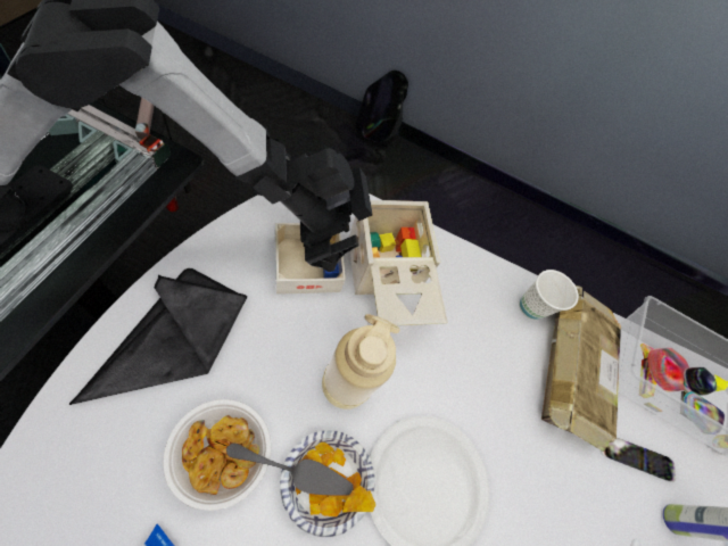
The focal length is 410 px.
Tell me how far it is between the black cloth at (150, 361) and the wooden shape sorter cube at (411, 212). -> 556 mm.
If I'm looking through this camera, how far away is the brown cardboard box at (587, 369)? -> 789 mm.
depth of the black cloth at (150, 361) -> 707 mm.
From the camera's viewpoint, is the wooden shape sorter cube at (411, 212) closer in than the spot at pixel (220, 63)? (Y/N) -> Y.
